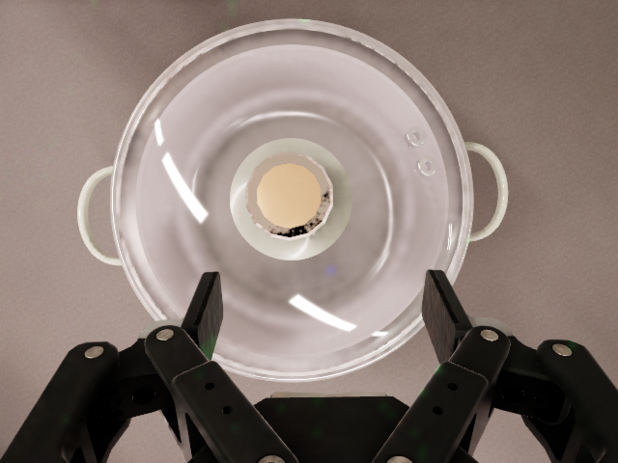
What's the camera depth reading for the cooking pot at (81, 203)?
322 mm
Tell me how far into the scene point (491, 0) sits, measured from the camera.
438 mm
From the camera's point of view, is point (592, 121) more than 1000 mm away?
no
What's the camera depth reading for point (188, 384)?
108 mm
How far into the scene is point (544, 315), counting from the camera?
441 mm
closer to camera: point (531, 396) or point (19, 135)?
point (531, 396)
